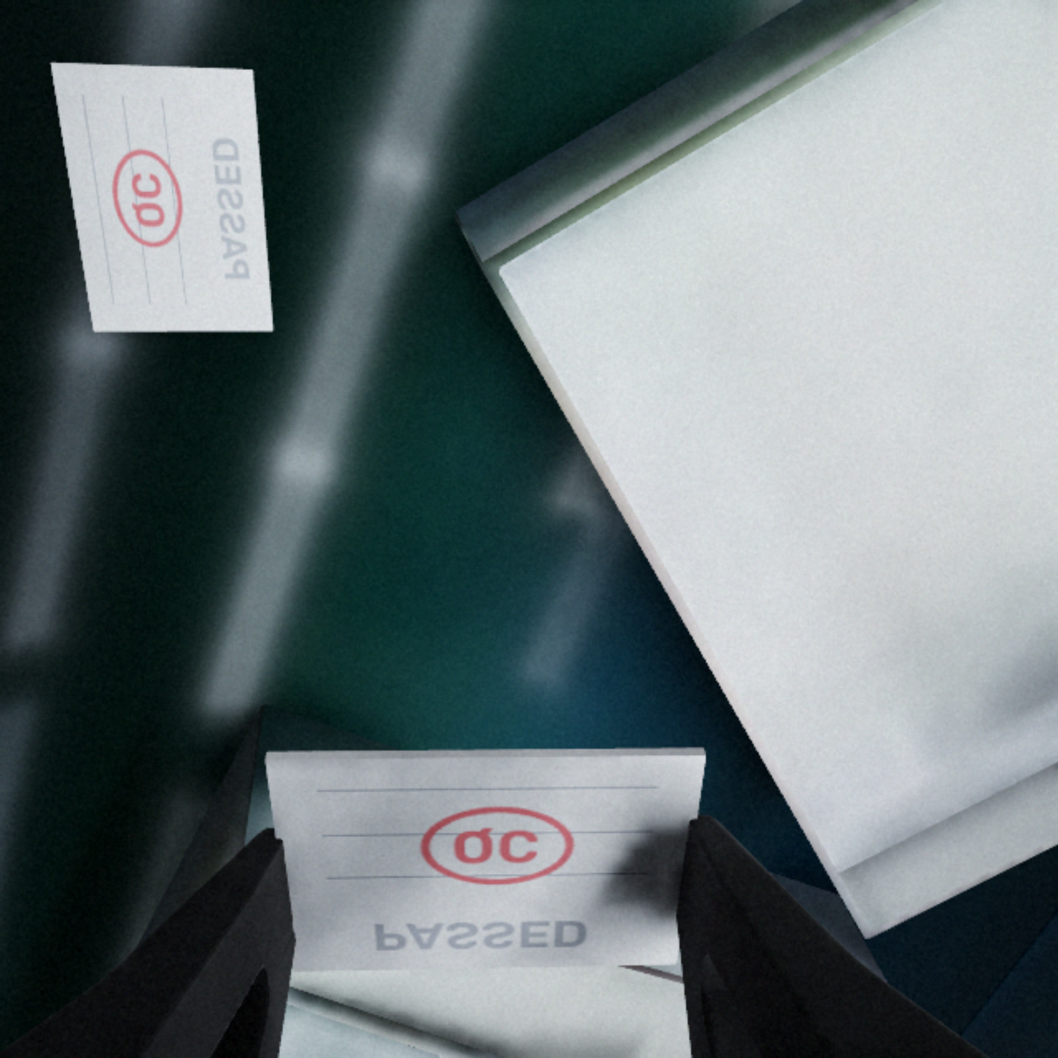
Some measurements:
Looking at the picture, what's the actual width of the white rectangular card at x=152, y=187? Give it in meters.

0.033 meters

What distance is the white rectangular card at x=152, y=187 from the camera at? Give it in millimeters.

177 millimeters

